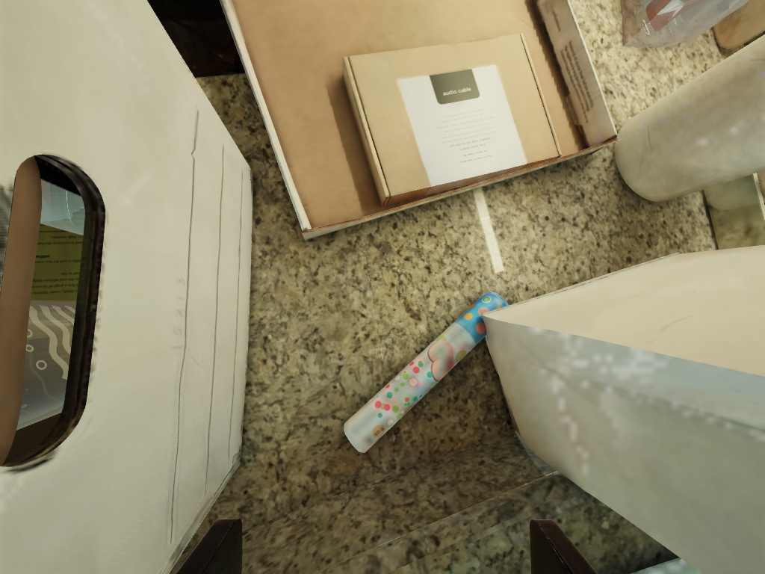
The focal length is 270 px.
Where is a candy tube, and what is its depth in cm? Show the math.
Position in the image: (460, 335)
Edge pixels: (350, 442), (502, 297)
Size in the image = sqrt((502 - 350)^2 + (442 - 297)^2) = 210 px
Real size ≈ 21.9 cm
Distance from the camera = focal length * real size / size in the image = 270 * 21.9 / 210 = 28.2 cm
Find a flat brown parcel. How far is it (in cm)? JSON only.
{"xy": [445, 140], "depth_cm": 30.8}
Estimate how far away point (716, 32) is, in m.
0.430
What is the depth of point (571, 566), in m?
0.064
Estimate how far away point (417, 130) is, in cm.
30.3
